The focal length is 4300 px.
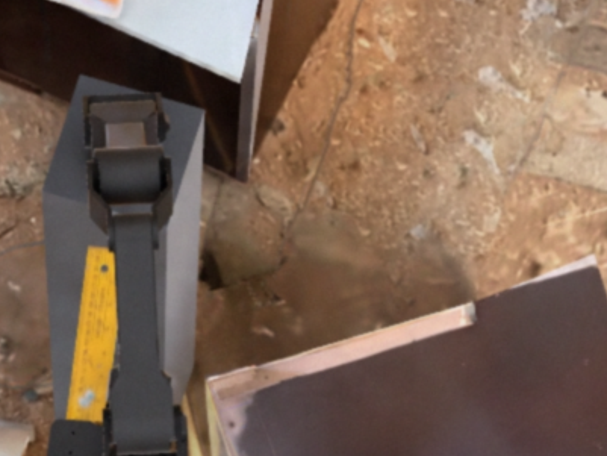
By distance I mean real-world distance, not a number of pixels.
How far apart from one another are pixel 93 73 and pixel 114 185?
1.337 metres

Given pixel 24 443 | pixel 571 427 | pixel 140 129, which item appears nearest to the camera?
pixel 140 129

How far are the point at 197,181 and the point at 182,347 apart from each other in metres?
0.473

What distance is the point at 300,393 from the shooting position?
4857 mm

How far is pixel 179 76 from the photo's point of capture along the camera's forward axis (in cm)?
553.4

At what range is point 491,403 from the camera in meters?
4.855

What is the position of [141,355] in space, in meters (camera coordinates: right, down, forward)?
(-0.156, 0.123, 4.149)

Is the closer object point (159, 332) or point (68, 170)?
point (68, 170)

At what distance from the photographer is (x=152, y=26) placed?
5037 mm

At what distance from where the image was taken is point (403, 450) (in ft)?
15.858

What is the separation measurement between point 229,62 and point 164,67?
1.709 feet

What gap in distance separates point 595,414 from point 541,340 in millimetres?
108

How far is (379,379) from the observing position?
4.863 meters

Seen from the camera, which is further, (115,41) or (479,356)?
(115,41)

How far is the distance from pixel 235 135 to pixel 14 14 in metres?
0.330

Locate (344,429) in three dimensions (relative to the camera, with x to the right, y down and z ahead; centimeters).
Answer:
(4.6, 22.7, 484.2)

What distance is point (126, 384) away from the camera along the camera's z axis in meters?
4.142

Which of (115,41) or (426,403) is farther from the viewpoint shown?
(115,41)

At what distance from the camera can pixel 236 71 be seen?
5021 mm

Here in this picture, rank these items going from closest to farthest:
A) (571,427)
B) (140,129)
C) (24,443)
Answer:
(140,129) < (571,427) < (24,443)

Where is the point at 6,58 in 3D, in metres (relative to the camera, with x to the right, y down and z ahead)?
(-0.382, -0.218, 5.538)

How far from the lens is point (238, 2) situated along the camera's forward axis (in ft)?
16.573

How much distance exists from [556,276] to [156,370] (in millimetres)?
898
